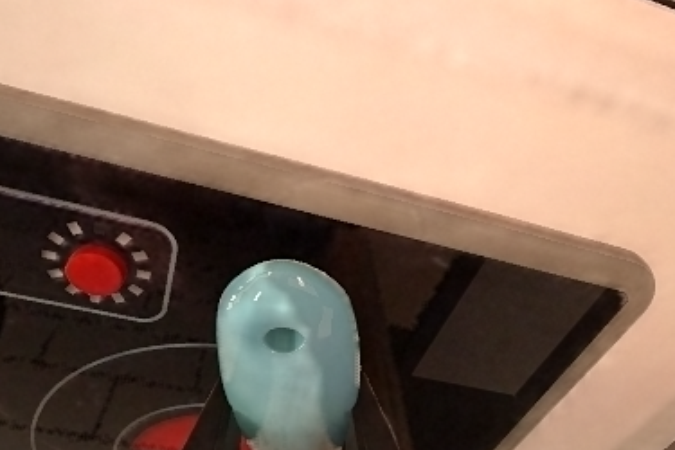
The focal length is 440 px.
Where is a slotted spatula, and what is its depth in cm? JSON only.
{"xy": [274, 339], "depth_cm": 5.4}
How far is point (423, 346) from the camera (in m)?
0.107
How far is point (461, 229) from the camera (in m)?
0.089
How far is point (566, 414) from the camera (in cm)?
12.8
